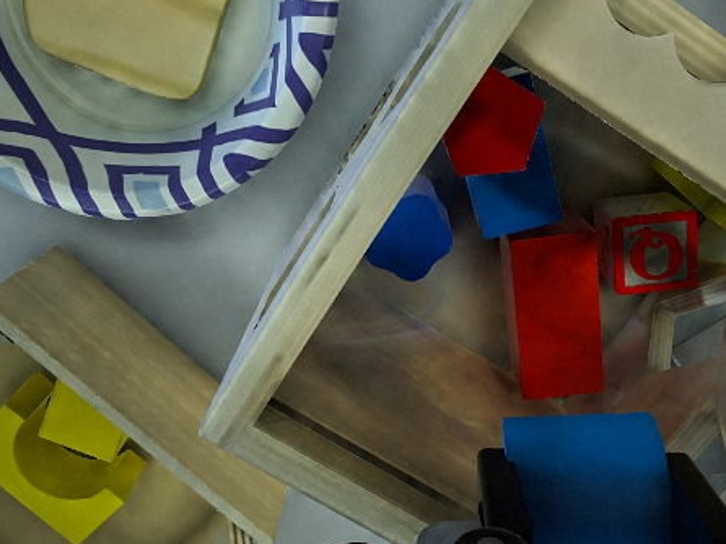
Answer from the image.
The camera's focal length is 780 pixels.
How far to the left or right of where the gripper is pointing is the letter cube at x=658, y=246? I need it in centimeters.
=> right 4.8 centimeters
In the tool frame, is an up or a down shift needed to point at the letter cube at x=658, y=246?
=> up
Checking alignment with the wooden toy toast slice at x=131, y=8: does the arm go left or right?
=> left
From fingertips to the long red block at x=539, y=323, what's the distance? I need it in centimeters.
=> 12.0 centimeters
